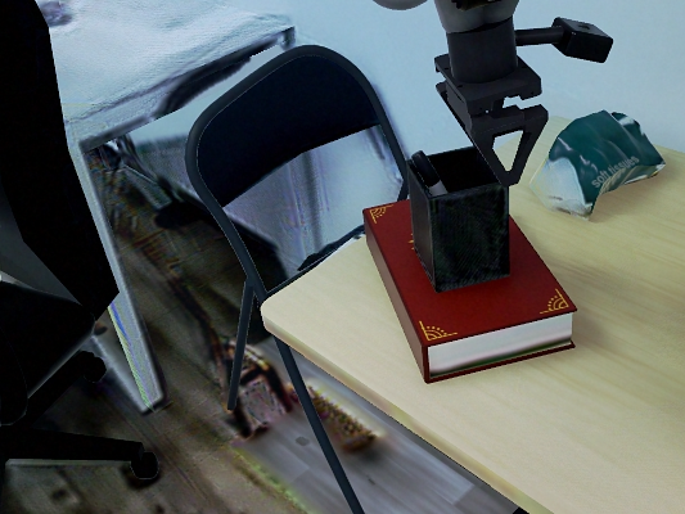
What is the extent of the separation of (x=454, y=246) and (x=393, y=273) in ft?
0.323

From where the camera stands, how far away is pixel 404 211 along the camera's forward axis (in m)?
1.039

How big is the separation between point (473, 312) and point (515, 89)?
0.284 metres

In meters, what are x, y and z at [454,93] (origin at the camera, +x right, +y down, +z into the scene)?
(0.097, -0.141, 0.697)

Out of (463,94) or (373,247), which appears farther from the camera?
(373,247)

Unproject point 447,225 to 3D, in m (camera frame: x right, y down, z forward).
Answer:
(0.111, -0.033, 0.848)

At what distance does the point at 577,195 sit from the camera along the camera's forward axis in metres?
1.055

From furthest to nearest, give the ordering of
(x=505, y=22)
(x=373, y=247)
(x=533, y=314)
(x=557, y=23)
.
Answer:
(x=373, y=247) > (x=533, y=314) > (x=557, y=23) > (x=505, y=22)

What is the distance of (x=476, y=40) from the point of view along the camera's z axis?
0.655 m

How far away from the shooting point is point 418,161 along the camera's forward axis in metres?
0.879

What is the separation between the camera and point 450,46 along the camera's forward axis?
678 mm

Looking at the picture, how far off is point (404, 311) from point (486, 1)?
38.1cm

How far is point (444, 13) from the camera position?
2.106 ft

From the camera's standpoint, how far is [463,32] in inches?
25.82

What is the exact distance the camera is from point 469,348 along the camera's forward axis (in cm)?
85.3

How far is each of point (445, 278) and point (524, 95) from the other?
0.906 feet

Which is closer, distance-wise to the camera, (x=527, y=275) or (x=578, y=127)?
(x=527, y=275)
